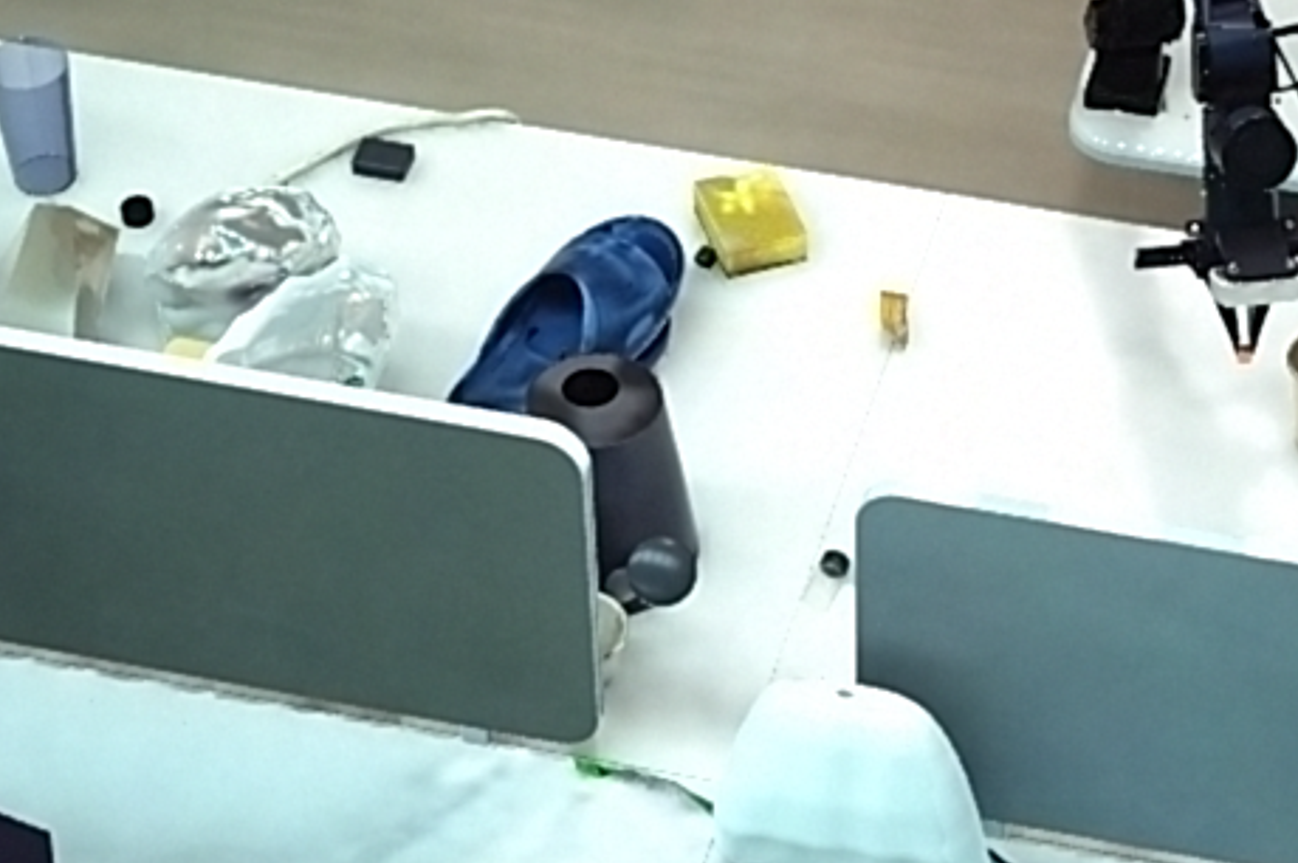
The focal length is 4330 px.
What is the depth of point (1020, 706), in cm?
313.9
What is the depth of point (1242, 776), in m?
3.14
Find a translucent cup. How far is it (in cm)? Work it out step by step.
Position in the image: (21, 94)
Edge pixels: (18, 37), (58, 194)
Size in the image = √((58 - 18)² + (194 - 37)²) = 162 px
Physical size ≈ 14.1 cm
Depth = focal length × physical size / size in the image = 4330 × 14.1 / 162 = 376.9 cm
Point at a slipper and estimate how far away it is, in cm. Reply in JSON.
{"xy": [605, 274], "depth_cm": 354.0}
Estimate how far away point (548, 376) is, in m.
3.35
